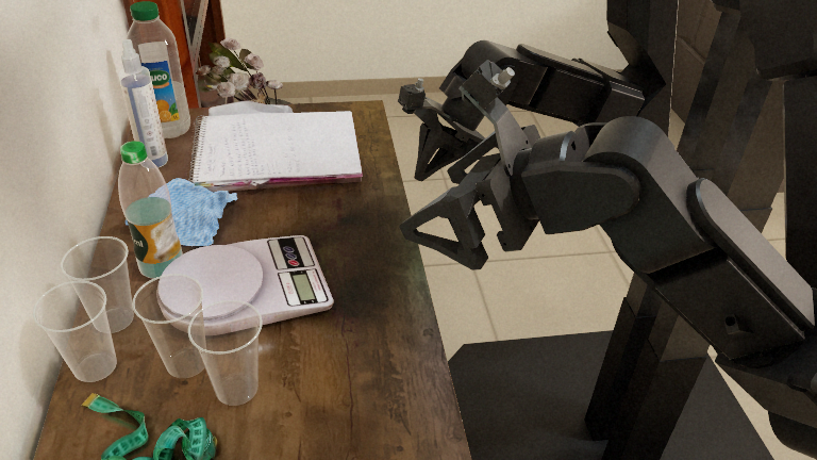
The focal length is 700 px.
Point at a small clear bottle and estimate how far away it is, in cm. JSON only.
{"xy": [147, 207], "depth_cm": 90.3}
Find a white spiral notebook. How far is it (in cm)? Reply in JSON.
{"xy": [248, 129], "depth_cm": 125.8}
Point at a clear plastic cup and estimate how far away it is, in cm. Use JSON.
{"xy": [222, 328], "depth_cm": 81.7}
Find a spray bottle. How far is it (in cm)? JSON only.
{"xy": [146, 104], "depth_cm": 112.1}
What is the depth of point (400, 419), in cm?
81.9
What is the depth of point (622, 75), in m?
1.108
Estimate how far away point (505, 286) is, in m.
2.086
